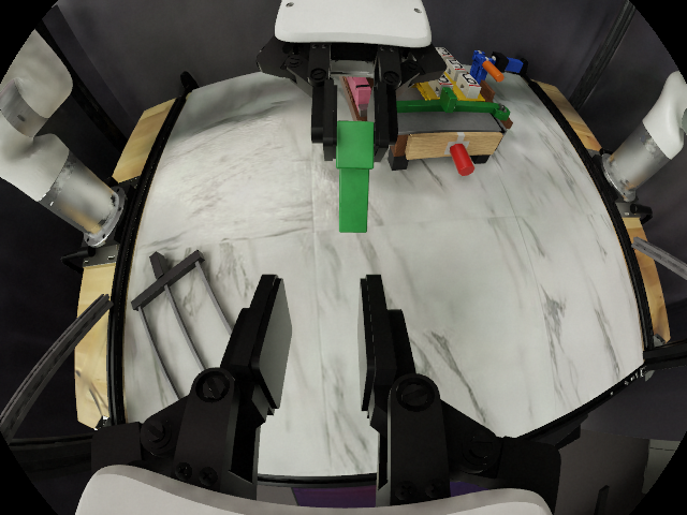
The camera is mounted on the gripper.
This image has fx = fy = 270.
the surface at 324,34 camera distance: 11.7 cm
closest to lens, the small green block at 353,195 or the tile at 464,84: The small green block
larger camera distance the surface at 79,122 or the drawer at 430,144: The surface at 79,122
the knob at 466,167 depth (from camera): 29.8 cm
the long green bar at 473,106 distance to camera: 30.3 cm
